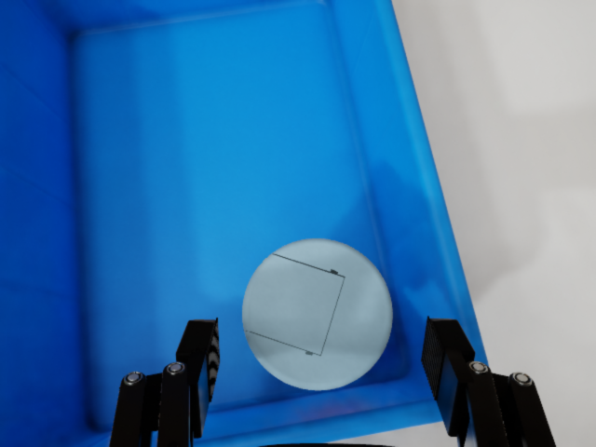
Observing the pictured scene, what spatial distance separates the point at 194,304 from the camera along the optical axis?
0.801ft

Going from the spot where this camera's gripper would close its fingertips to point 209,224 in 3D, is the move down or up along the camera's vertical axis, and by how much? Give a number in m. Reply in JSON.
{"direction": "up", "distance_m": 0.034}

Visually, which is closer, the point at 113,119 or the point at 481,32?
the point at 113,119

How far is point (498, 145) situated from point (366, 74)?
3.42 inches

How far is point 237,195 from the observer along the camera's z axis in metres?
0.260

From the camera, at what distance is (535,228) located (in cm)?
26.0

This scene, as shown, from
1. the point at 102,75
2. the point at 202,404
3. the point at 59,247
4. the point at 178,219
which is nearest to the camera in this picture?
the point at 202,404

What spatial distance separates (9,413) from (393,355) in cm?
15.8

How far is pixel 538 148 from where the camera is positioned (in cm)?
27.2

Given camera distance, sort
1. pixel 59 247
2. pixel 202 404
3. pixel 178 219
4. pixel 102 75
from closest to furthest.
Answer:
pixel 202 404 < pixel 59 247 < pixel 178 219 < pixel 102 75

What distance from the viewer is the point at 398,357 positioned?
0.237m

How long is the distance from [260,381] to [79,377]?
82 mm

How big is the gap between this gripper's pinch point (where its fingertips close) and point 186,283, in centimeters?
10.9

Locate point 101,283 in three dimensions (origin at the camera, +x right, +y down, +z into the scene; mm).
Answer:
(-96, 29, 247)

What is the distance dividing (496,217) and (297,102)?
0.398 feet

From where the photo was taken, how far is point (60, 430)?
0.206 meters

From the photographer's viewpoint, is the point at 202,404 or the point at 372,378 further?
the point at 372,378

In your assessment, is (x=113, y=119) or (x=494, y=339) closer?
(x=494, y=339)

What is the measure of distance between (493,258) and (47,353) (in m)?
0.210

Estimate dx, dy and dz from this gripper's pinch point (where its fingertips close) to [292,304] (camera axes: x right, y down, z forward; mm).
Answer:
(-9, -9, 6)

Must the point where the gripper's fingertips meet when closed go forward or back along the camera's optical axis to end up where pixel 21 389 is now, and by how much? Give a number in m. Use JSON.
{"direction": "forward", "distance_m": 0.029}

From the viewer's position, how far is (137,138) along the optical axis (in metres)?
0.269

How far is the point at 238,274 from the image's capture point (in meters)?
0.248

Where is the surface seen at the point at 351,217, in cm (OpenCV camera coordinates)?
(2.7, -0.3, 25.7)

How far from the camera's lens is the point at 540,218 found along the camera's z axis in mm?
261

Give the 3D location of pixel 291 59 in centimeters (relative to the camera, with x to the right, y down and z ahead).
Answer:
(-0.4, -9.2, 28.3)

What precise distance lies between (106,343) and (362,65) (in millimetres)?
181
